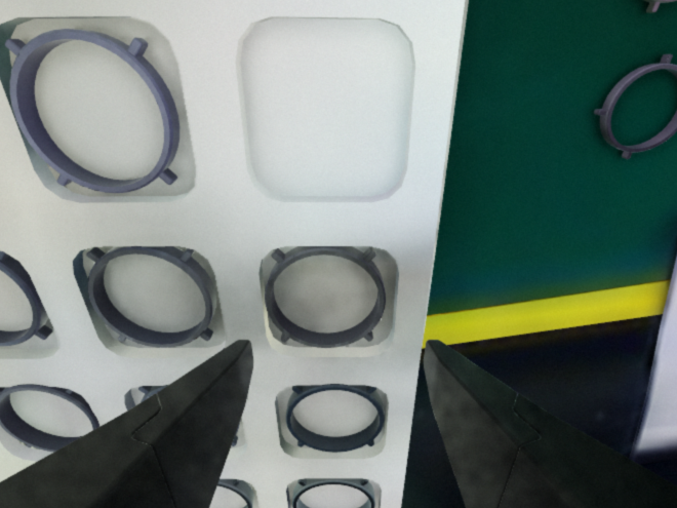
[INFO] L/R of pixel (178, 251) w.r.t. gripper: left
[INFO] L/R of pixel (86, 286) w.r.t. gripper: left
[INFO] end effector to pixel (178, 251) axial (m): 0.033
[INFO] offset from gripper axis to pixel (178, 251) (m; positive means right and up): [-0.059, 0.017]
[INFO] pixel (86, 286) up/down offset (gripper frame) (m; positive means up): 0.002
